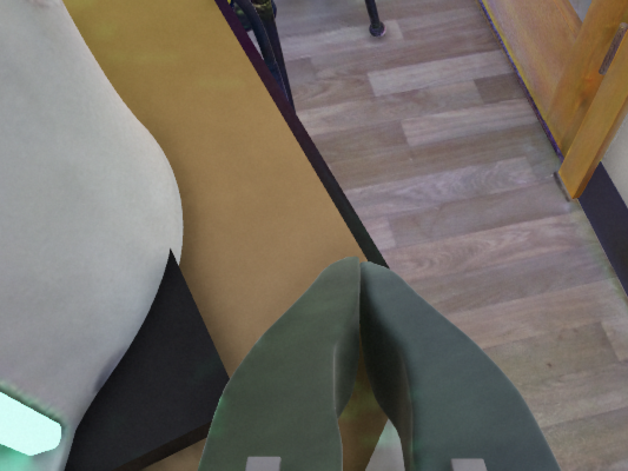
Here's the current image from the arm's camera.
<question>camera to the spot at pixel 163,276 distance pls
Answer in centimetres. Tell me briefly.</question>
<answer>Somewhere near 18.3 centimeters.</answer>
<question>What's the depth of the spot at pixel 158,177 in this frame? Answer in centimetres. Tell me briefly.</question>
<answer>It's 19.0 centimeters away.</answer>
<question>Depth to the spot at pixel 114,442, please. Answer in centimetres. Tell me briefly.</question>
<answer>Looks like 16.0 centimeters.</answer>
<question>Work out which of the spot at pixel 93,214 and the spot at pixel 533,24 is closer to the camera. Tell me briefly.</question>
<answer>The spot at pixel 93,214, it seems.</answer>
<question>Looking at this photo, what's the depth of the spot at pixel 84,449? Answer in centimetres. Tell me briefly.</question>
<answer>It's roughly 16.0 centimeters from the lens.</answer>
